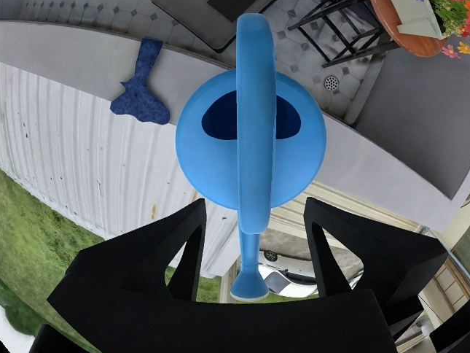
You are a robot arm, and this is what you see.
fingertips to the blue watering can, full move in tool frame pls
A) left by 0 inches, up by 1 inch, forward by 0 inches
B) left by 0 inches, down by 1 inch, forward by 0 inches
A) left by 0 inches, up by 1 inch, forward by 0 inches
fingertips to the potted flowers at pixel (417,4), full move in tool frame pls
A) right by 12 inches, up by 10 inches, forward by 8 inches
B) left by 12 inches, down by 10 inches, forward by 8 inches
C) right by 12 inches, down by 10 inches, forward by 8 inches
D) left by 12 inches, up by 10 inches, forward by 8 inches
A) right by 12 inches, up by 10 inches, forward by 8 inches
fingertips to the dark blue cloth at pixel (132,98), full move in tool frame pls
A) left by 7 inches, up by 2 inches, forward by 7 inches
B) right by 7 inches, up by 2 inches, forward by 7 inches
C) left by 7 inches, down by 2 inches, forward by 7 inches
D) right by 7 inches, down by 2 inches, forward by 7 inches
A) left by 7 inches, up by 2 inches, forward by 7 inches
